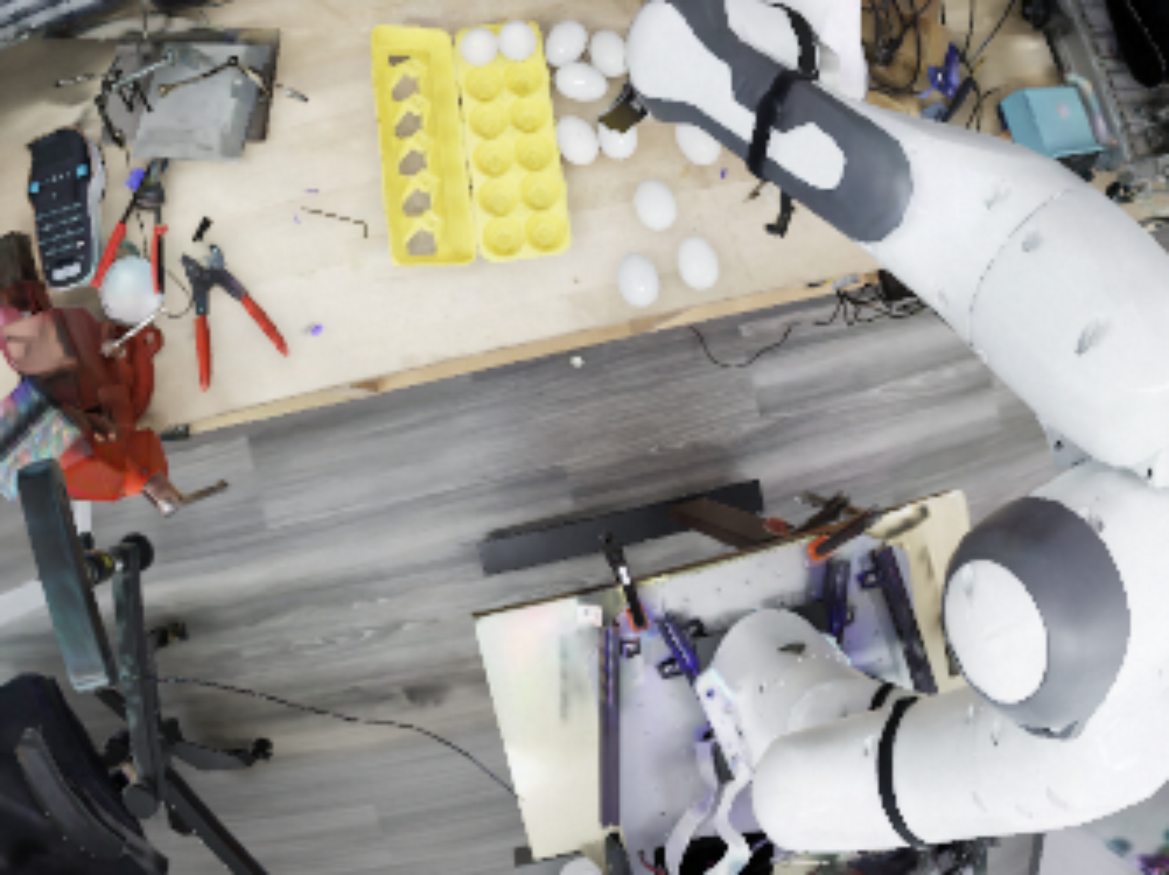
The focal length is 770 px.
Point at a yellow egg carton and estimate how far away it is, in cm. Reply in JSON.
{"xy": [519, 218], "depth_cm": 84.1}
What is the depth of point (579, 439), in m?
1.808
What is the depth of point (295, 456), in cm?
176.6
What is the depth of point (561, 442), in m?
1.805
